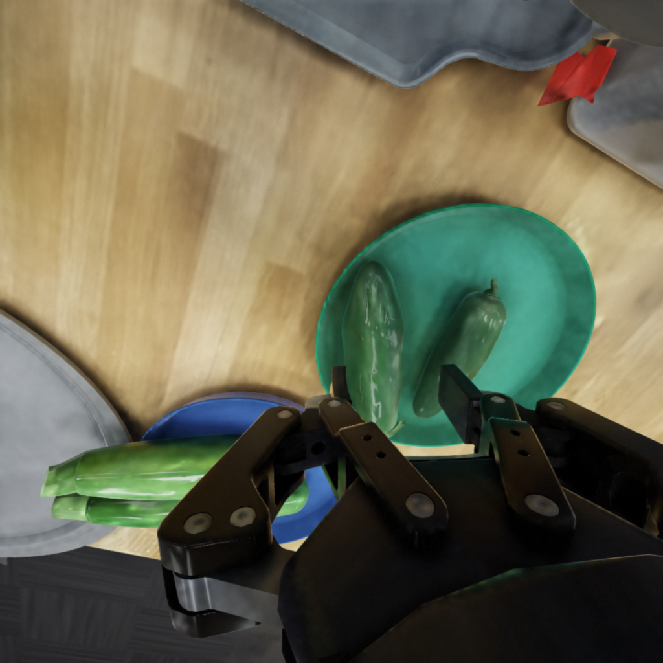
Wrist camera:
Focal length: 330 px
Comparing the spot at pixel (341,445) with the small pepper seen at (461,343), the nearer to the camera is the spot at pixel (341,445).
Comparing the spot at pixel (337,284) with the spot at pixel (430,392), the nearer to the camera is the spot at pixel (337,284).
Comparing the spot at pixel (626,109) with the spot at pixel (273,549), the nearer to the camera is the spot at pixel (273,549).
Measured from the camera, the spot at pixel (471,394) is 5.3 inches away.
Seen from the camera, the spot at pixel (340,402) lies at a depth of 4.9 inches.
